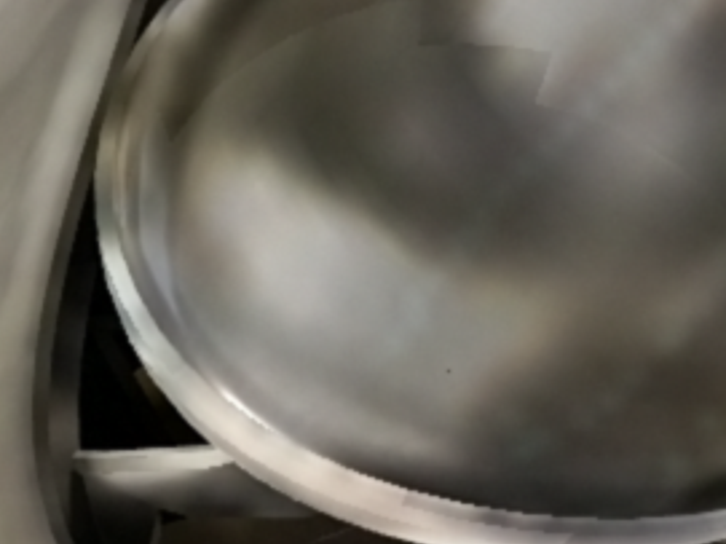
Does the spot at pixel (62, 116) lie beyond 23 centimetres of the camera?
Yes.
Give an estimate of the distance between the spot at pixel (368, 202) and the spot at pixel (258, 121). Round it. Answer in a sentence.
The estimated distance from the spot at pixel (258, 121) to the spot at pixel (368, 202) is 1 centimetre.
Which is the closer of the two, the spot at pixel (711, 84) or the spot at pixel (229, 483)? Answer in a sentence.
Of the spot at pixel (229, 483) and the spot at pixel (711, 84), the one nearer the lens is the spot at pixel (711, 84).
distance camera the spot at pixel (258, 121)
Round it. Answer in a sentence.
From where the picture was taken, the spot at pixel (258, 121) is about 33 centimetres away.
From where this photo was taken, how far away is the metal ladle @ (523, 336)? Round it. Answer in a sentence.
The metal ladle @ (523, 336) appears at a camera distance of 33 centimetres.
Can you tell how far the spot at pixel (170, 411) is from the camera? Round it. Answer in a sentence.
The z-distance from the camera to the spot at pixel (170, 411) is 56 centimetres.
